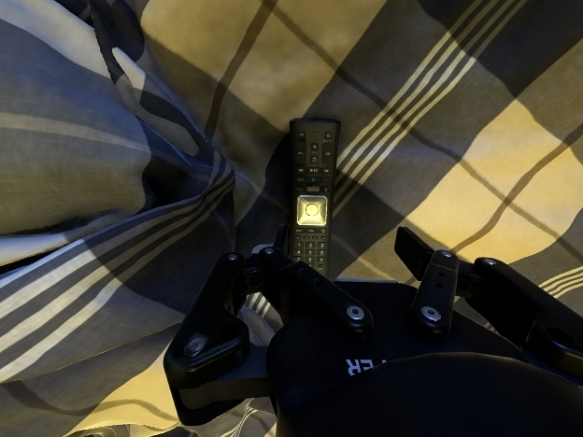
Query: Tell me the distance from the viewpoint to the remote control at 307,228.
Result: I'd say 230 mm.
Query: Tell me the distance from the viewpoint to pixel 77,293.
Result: I'd say 100 mm.
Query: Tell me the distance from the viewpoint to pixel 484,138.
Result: I'd say 198 mm.
